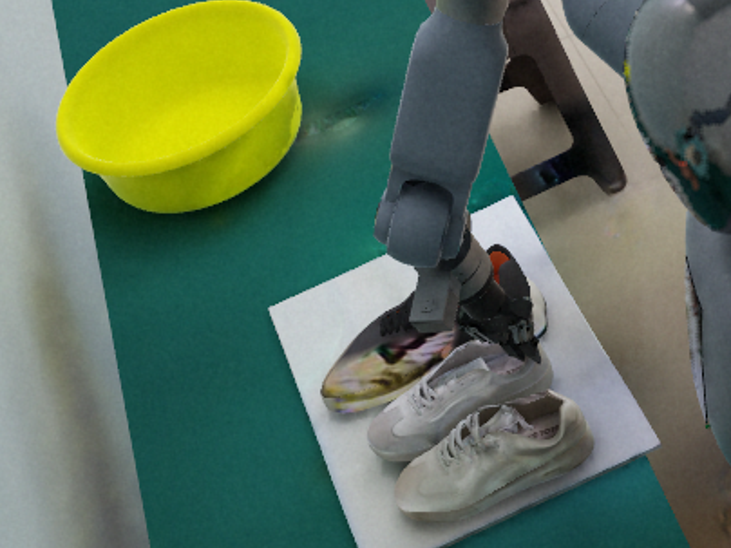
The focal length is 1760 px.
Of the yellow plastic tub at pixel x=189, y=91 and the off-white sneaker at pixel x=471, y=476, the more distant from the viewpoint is the yellow plastic tub.
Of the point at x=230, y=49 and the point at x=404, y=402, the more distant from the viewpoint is the point at x=230, y=49.
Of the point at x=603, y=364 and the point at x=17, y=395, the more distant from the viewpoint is the point at x=17, y=395.
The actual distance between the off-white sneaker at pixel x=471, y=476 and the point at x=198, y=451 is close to 0.4 m.
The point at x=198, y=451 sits 2.3 m from the camera.
